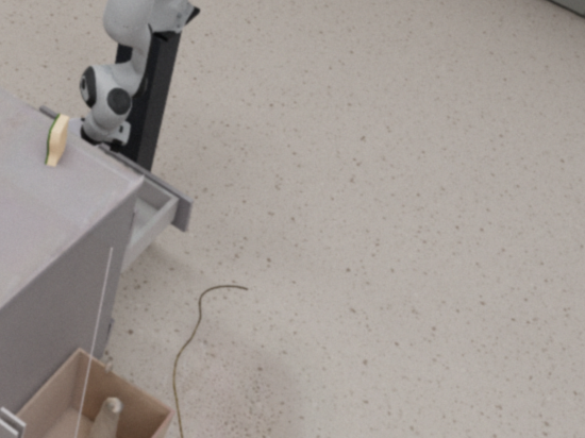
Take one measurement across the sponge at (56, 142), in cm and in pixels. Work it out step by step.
Actual span ≈ 12.9 cm
Edge pixels: (53, 165), (60, 113)
Apparent span = √((60 − 53)² + (165 − 113)²) = 52 px
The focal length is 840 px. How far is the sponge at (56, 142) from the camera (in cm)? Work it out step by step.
Depth = focal length × actual span / apparent span = 840 × 12.9 / 52 = 208.4 cm
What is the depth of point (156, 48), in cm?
250.4
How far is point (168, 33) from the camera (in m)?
2.49
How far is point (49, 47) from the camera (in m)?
3.72
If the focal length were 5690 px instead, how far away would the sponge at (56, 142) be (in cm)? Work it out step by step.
Depth = focal length × actual span / apparent span = 5690 × 12.9 / 52 = 1411.6 cm
